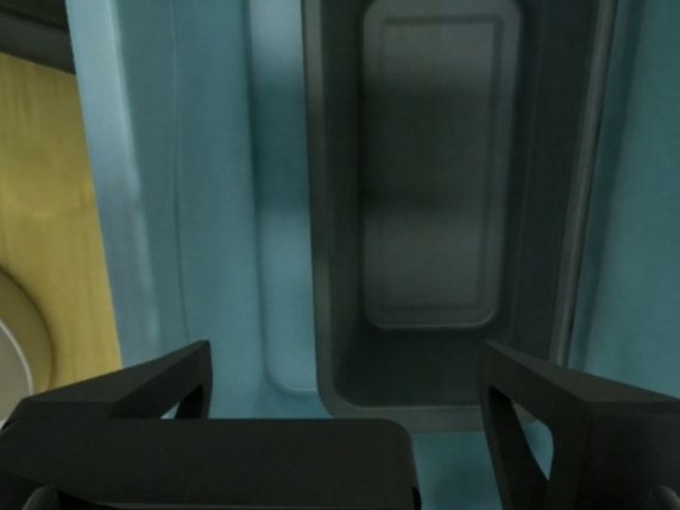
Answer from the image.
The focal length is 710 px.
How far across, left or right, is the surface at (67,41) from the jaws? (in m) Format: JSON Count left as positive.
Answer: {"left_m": 0.119}
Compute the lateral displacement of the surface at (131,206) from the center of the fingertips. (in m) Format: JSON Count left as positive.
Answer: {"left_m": 0.065}
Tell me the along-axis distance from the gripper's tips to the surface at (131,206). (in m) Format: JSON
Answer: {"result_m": 0.032}
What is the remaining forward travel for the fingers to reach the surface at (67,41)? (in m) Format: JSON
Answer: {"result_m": 0.152}
